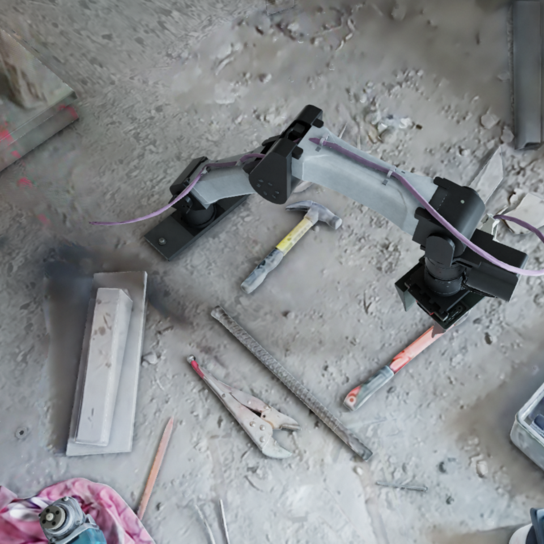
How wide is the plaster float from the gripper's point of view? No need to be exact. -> Approx. 10 cm
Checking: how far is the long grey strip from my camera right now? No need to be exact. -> Approx. 133 cm
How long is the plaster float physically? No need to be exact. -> Approx. 31 cm
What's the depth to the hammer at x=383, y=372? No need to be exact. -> Approx. 99 cm
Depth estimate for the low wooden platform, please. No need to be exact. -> Approx. 123 cm
